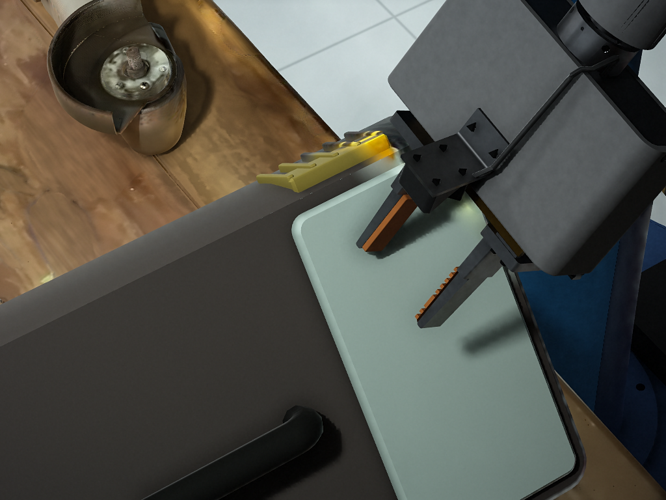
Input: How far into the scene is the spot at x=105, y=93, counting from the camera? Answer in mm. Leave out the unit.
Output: 1646
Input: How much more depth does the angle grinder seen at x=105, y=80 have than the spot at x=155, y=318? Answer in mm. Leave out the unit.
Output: 535
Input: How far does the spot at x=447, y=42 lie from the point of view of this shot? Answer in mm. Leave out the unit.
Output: 1081
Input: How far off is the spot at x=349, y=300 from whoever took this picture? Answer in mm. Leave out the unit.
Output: 1152
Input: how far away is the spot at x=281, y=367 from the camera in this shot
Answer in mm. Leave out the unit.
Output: 1143
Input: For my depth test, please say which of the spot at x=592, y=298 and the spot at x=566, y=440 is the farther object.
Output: spot at x=592, y=298
